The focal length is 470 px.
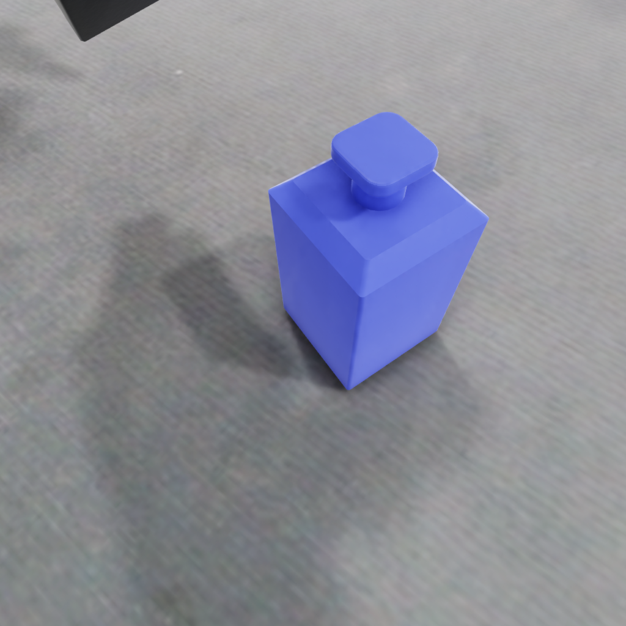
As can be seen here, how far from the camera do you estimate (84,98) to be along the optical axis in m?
0.270

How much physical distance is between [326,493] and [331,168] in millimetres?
107

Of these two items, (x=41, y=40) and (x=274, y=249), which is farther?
(x=41, y=40)

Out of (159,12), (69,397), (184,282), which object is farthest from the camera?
(159,12)

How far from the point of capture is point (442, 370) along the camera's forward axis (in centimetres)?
18.5

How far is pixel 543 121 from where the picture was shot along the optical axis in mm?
255

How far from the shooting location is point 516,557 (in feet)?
0.500

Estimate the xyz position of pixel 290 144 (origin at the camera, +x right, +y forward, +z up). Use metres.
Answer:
(-0.012, 0.249, 0.089)

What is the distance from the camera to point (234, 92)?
0.271 meters

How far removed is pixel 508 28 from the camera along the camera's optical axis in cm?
29.8

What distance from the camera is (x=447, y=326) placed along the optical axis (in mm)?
194

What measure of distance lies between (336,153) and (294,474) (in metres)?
0.109

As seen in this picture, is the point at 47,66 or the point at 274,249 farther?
the point at 47,66

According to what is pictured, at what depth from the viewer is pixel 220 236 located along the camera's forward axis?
0.219 m

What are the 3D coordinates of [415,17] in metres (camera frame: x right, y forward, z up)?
(0.066, 0.306, 0.191)

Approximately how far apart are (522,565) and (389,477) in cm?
4.9

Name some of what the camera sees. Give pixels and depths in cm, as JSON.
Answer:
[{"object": "blue bottle shaped block", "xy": [377, 189], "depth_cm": 11.2}]
